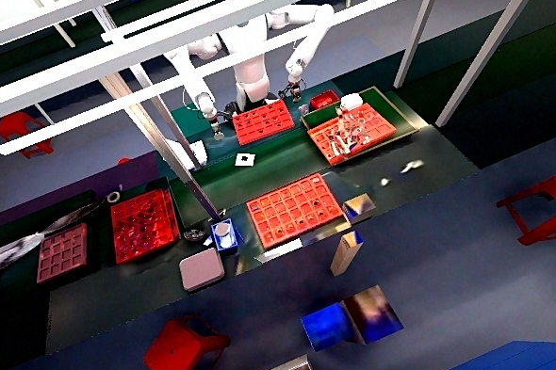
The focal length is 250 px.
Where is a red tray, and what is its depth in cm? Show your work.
Position in the image: (144, 214)
Opposite edges: (114, 236), (168, 215)
Span in pixels = √((168 − 114)² + (236 − 215)²) = 58 px
Real span ≈ 33.5 cm
Distance from the camera = focal length × real span / span in pixels = 250 × 33.5 / 58 = 144.4 cm
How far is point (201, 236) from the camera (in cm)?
141.1
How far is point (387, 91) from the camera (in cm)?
177.3
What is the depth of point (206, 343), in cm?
154.1
